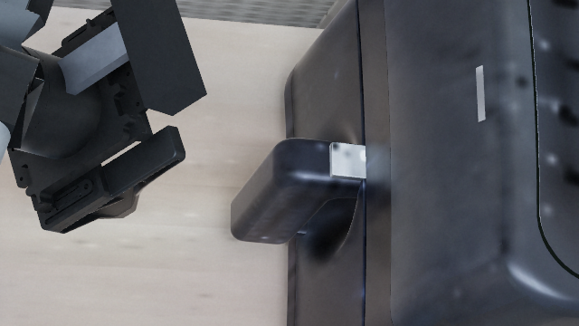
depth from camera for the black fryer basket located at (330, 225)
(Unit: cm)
approx. 113.7 cm
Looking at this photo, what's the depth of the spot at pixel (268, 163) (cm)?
approx. 106.6 cm
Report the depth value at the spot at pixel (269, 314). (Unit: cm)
approx. 117.2 cm
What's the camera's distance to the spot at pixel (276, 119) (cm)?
approx. 123.1 cm
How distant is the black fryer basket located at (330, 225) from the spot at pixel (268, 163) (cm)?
approx. 9.3 cm
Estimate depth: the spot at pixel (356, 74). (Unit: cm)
approx. 108.2 cm
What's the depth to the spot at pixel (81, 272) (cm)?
approx. 114.3 cm
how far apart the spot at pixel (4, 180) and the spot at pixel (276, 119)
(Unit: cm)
approx. 21.0 cm
